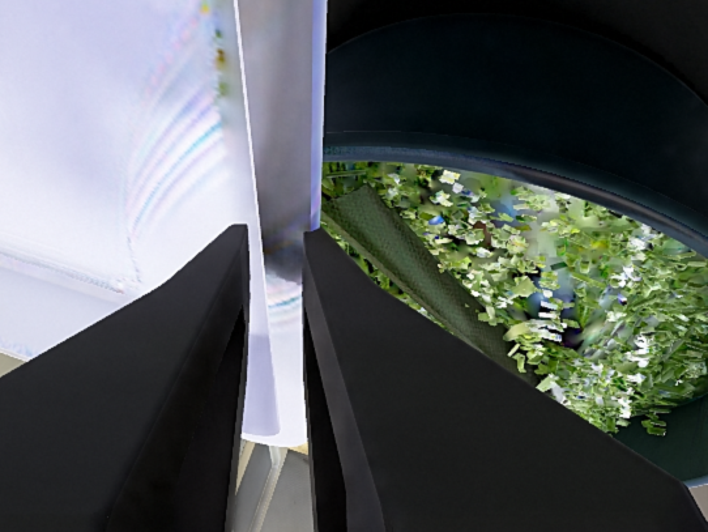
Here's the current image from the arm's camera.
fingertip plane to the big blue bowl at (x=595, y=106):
7.2 in
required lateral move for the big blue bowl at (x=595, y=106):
right
